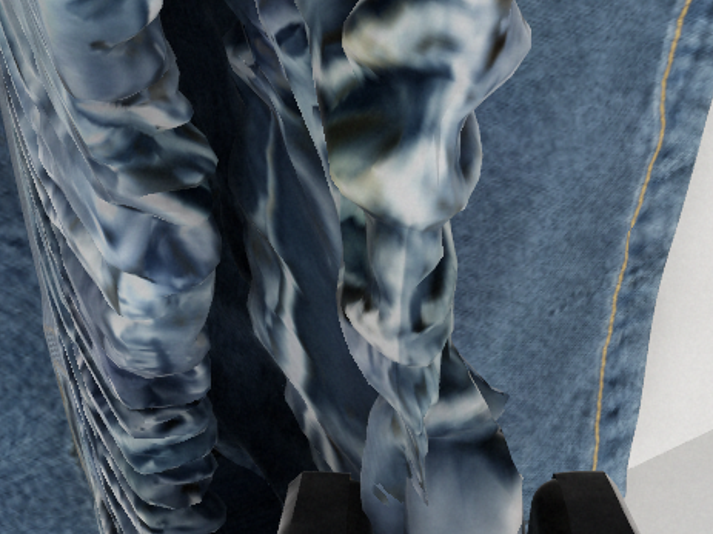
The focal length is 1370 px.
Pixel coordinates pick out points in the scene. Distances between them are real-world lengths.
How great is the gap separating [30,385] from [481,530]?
16.2cm

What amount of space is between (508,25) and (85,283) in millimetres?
65

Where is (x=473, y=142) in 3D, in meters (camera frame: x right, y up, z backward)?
(0.007, 0.007, -0.077)

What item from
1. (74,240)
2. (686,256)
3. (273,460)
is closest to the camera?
(74,240)

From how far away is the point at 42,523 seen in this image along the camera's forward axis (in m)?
0.261

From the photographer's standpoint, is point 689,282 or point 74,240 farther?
point 689,282

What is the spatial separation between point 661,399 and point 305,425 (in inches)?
10.51

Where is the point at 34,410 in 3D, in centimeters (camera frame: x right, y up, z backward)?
(-5.7, -2.5, -24.2)

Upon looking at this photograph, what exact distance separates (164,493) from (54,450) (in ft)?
0.388

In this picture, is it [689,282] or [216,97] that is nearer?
[216,97]

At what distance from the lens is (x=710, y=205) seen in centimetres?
33.3

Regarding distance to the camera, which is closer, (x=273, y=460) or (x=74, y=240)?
(x=74, y=240)

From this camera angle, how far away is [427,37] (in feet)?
0.222

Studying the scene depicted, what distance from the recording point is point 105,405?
0.444 feet

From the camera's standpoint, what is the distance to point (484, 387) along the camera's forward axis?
9.7 cm

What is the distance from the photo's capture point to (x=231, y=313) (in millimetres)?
194

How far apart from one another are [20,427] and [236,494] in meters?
0.044

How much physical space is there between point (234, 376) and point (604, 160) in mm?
124

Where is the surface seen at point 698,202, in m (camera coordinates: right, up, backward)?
(0.083, 0.016, -0.331)

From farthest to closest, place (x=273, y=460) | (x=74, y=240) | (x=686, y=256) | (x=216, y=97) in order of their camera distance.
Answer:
(x=686, y=256) → (x=273, y=460) → (x=216, y=97) → (x=74, y=240)

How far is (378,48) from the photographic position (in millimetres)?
69

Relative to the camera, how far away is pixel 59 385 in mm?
232

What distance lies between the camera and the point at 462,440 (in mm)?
93
